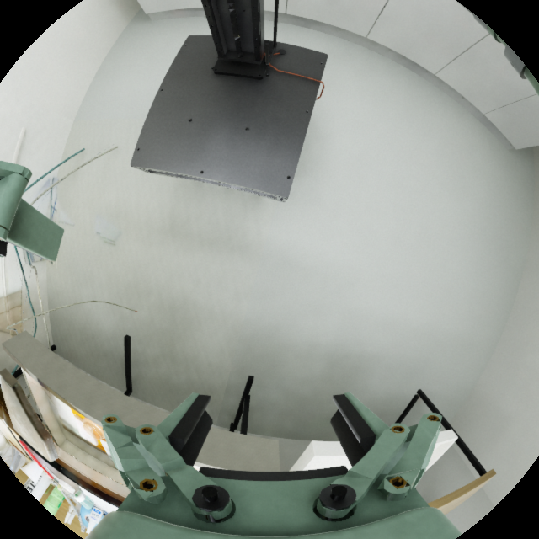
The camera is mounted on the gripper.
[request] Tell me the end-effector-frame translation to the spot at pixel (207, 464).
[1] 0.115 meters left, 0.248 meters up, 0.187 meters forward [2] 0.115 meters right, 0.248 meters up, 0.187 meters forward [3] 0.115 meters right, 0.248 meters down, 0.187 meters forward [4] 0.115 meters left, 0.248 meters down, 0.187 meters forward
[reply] 4
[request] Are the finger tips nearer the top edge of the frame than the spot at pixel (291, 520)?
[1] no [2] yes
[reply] 2
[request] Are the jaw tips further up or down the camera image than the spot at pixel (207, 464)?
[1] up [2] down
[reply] 1
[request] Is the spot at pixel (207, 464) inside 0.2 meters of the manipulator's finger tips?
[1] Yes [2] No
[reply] 2
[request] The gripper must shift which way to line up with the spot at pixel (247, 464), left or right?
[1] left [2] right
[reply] 1
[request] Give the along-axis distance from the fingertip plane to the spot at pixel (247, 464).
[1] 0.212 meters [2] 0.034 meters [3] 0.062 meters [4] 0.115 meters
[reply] 1
